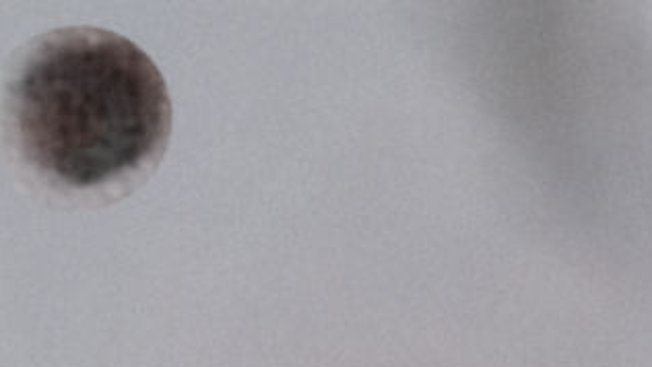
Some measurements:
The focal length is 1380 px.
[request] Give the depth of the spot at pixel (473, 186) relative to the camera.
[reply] about 16.8 cm
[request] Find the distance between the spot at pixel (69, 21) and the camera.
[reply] about 16.8 cm
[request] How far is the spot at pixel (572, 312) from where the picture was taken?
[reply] about 16.9 cm
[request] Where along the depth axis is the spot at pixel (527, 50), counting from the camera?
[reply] about 16.6 cm
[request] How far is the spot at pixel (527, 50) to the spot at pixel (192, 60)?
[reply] about 4.1 cm
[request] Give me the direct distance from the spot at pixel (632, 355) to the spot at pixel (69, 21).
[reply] about 8.0 cm
